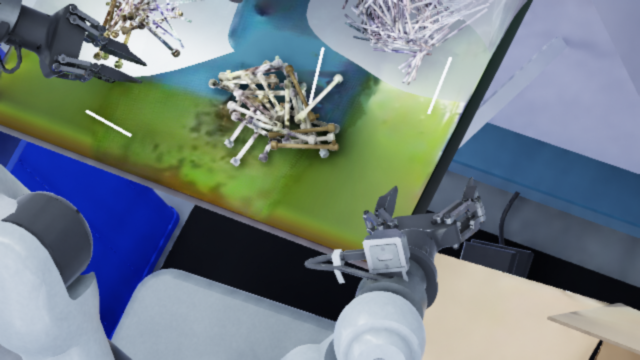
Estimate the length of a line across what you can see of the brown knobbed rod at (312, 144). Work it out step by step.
True size ≈ 8.3 cm
Endpoints: (271, 144), (338, 145)
Size in the image = √((338 - 271)² + (145 - 144)²) = 67 px
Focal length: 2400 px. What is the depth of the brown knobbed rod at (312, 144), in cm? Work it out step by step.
Distance from the camera = focal length × true size / size in the image = 2400 × 8.3 / 67 = 297.3 cm
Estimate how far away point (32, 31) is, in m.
2.872
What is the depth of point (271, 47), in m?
3.036
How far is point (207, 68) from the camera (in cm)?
305.6
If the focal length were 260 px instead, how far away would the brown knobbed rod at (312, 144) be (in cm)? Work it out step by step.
Distance from the camera = focal length × true size / size in the image = 260 × 8.3 / 67 = 32.2 cm
